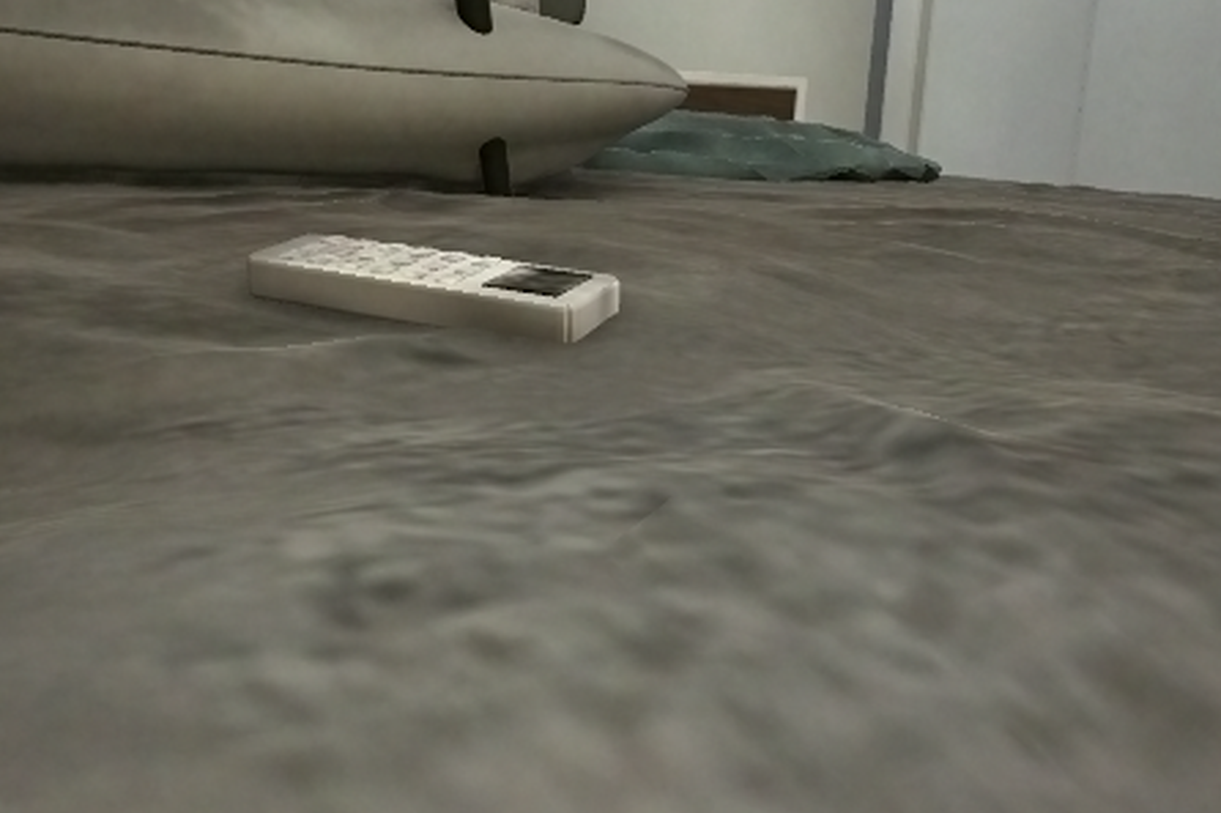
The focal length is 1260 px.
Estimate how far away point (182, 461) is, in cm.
31.1
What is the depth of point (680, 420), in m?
0.35
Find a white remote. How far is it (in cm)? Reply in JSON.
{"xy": [518, 302], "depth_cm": 42.6}
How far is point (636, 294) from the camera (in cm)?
47.9
